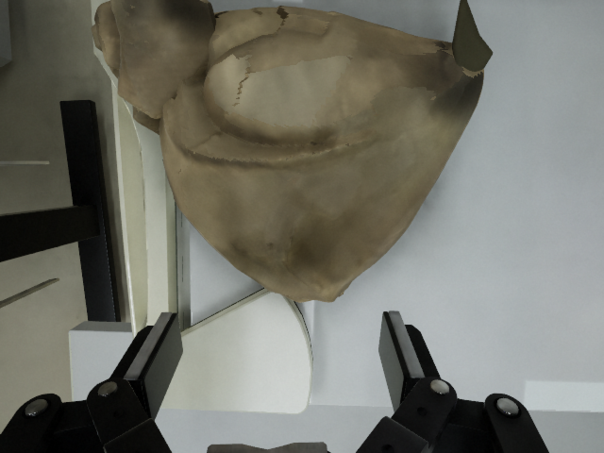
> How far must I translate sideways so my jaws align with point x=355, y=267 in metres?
right by 0.033 m
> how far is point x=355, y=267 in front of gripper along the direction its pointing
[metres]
0.006 m
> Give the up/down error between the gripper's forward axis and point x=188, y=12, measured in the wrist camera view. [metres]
up by 0.123 m
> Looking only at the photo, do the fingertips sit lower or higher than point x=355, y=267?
lower
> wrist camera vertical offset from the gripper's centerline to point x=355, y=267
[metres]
up by 0.020 m
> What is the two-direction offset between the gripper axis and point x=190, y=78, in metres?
left by 0.038 m / up by 0.099 m
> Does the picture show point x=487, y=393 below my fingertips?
yes
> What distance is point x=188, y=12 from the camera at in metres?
0.148 m
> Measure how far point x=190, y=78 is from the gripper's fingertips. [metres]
0.110 m
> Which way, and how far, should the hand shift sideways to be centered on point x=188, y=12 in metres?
left by 0.036 m
